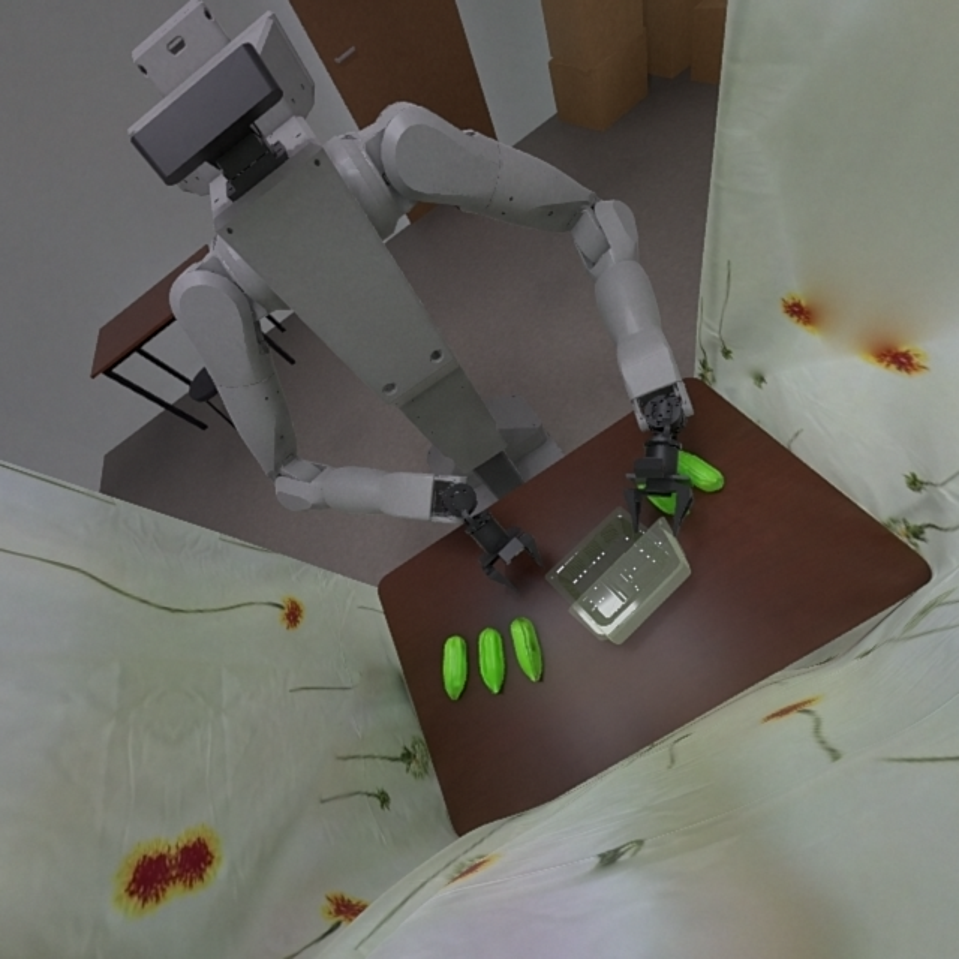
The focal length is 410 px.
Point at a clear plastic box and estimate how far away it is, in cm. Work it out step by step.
Location: (616, 591)
Opposite edges: (575, 617), (668, 524)
Size in the image = √((668 − 575)² + (617 − 524)²) = 132 px
Physical size ≈ 22.4 cm
Distance from the camera = focal length × physical size ÷ size in the image = 410 × 22.4 ÷ 132 = 69.6 cm
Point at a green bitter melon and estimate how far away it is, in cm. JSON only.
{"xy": [529, 663], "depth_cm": 83.1}
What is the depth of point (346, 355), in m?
0.76
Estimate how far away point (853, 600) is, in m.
0.71
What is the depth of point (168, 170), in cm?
46.5
